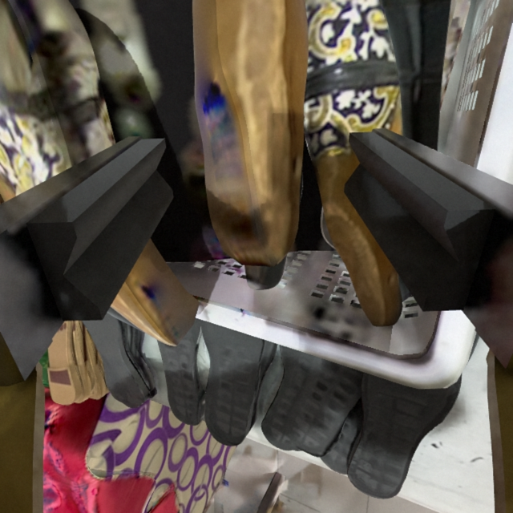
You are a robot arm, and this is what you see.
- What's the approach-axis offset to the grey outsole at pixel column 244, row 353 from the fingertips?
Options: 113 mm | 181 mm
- 181 mm
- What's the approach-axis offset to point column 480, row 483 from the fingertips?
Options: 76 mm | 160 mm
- 76 mm
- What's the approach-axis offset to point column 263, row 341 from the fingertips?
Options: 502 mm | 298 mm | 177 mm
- 177 mm
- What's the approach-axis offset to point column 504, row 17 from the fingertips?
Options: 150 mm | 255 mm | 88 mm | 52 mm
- 52 mm
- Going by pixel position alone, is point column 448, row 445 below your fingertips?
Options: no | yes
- yes
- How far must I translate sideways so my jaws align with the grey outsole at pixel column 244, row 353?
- left by 13 mm
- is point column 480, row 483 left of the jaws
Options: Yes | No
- No
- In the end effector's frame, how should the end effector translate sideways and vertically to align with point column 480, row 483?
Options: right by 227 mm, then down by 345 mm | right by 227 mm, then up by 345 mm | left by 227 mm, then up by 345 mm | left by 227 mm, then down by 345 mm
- right by 227 mm, then down by 345 mm
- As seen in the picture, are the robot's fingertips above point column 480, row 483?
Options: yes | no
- yes
